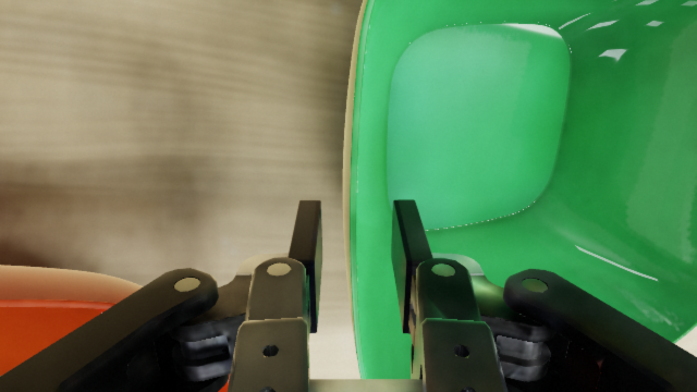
(1) The spot at column 132, row 46 is how far from the camera? Roughly is fine. Say it as you would aloud.
Solution: Seven inches
(2) What's the extra depth of the spot at column 567, row 203 beyond the spot at column 259, row 195? Roughly is fine. Say it as you would aloud.
Solution: Two inches
(3) So how far is the spot at column 404, row 258 from the spot at column 259, row 195? Roughly is fine. Say it as you would aloud.
Solution: Five inches
